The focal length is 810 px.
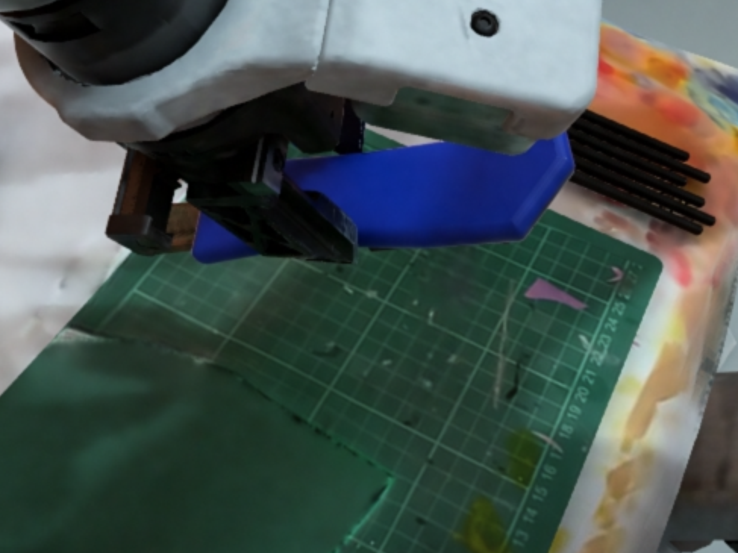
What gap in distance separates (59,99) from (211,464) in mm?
190

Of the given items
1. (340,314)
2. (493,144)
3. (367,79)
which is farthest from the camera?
(340,314)

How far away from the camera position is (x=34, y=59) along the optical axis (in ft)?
0.554

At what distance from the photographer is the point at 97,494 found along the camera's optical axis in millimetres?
309

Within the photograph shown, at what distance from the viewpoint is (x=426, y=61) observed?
0.480ft

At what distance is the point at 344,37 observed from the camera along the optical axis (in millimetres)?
146

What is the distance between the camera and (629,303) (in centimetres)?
37.1

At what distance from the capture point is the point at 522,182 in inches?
9.59

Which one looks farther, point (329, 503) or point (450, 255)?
point (450, 255)

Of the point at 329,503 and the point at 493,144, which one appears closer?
the point at 493,144

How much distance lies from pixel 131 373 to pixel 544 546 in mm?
181

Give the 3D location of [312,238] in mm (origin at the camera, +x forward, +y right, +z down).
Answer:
(227, -16, -11)

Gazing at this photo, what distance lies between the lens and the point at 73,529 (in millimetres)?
301

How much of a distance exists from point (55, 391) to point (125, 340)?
0.035 metres

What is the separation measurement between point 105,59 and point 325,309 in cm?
21.6

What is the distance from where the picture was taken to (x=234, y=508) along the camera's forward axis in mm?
308

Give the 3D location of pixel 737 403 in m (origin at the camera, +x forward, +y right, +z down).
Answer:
(0.424, 0.195, 0.067)
